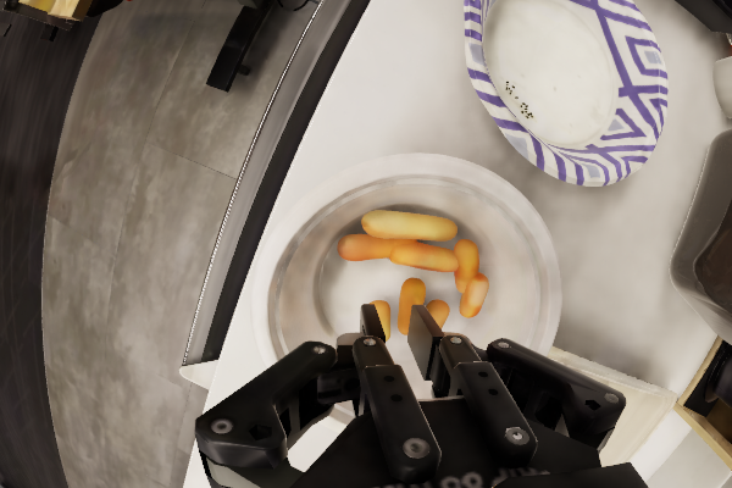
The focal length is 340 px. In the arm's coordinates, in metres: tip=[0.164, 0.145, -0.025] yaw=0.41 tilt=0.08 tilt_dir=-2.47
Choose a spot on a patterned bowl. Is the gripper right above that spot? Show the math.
Patterned bowl: pixel (534, 5)
Spot straight below the gripper: (384, 293)
Error right in the picture ≈ 0.089 m
Error up in the picture ≈ 0.196 m
Picture right, in the arm's axes = (cos(yaw), sin(yaw)) = (cos(0.41), sin(0.41)) = (0.917, 0.399)
Picture up, in the arm's axes = (-sin(yaw), cos(yaw)) = (-0.399, 0.917)
Move = error right * picture right + error up * picture up = 0.089 * (0.917, 0.399) + 0.196 * (-0.399, 0.917) = (0.003, 0.215) m
Target = tip + move = (0.164, 0.145) + (0.003, 0.215) = (0.167, 0.360) m
Distance to move = sqrt(0.003^2 + 0.215^2) = 0.215 m
Lined up (within 0.02 m)? 0.215 >= 0.02, so no
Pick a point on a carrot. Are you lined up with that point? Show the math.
Carrot: pixel (477, 289)
Spot straight below the gripper: (384, 293)
Error right in the picture ≈ 0.051 m
Error up in the picture ≈ 0.013 m
Picture right, in the arm's axes = (cos(yaw), sin(yaw)) = (cos(0.41), sin(0.41)) = (0.917, 0.399)
Picture up, in the arm's axes = (-sin(yaw), cos(yaw)) = (-0.399, 0.917)
Move = error right * picture right + error up * picture up = 0.051 * (0.917, 0.399) + 0.013 * (-0.399, 0.917) = (0.042, 0.032) m
Target = tip + move = (0.164, 0.145) + (0.042, 0.032) = (0.206, 0.177) m
Distance to move = sqrt(0.042^2 + 0.032^2) = 0.053 m
Lined up (within 0.02 m)? 0.053 >= 0.02, so no
